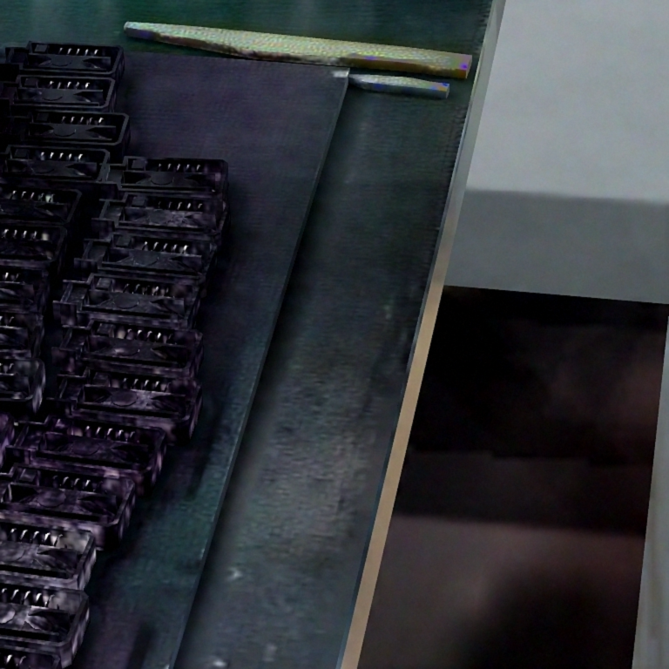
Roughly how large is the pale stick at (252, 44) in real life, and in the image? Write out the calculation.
Actual span ≈ 10.9 cm
Edge pixels: (123, 32), (470, 66)
Span in the image = sqrt((470 - 123)^2 + (66 - 32)^2) = 349 px
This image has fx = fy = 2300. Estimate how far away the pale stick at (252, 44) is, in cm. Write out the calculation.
Distance from the camera = focal length * actual span / span in the image = 2300 * 10.9 / 349 = 71.8 cm
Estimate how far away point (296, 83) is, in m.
0.69
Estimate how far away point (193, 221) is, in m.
0.61
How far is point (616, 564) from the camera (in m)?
1.06
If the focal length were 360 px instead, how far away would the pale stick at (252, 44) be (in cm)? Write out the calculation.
Distance from the camera = focal length * actual span / span in the image = 360 * 10.9 / 349 = 11.2 cm
